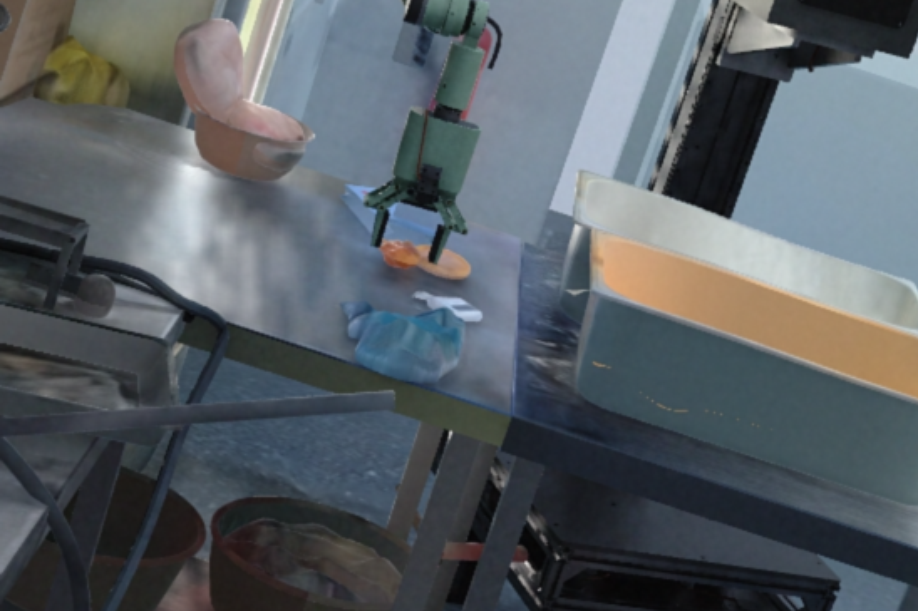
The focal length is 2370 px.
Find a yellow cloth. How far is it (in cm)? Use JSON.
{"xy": [81, 81], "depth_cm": 349.6}
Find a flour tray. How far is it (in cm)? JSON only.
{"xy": [892, 307], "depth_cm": 350.2}
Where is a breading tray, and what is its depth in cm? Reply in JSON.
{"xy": [675, 310], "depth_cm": 320.0}
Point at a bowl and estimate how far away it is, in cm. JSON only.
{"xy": [232, 143], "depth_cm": 336.1}
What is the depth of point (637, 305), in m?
2.88
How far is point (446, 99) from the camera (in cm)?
314.1
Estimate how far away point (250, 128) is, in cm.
336.8
